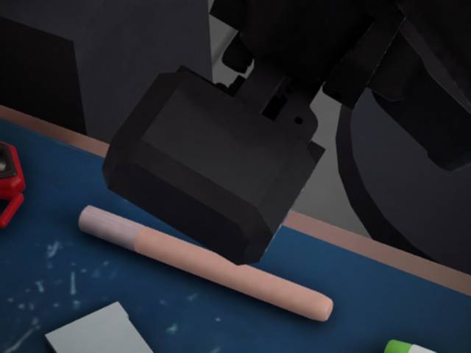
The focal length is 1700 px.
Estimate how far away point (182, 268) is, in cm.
74.8
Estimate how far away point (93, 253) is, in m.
0.761
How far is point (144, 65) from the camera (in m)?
0.947
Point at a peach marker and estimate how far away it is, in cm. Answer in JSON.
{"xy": [311, 302], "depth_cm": 72.5}
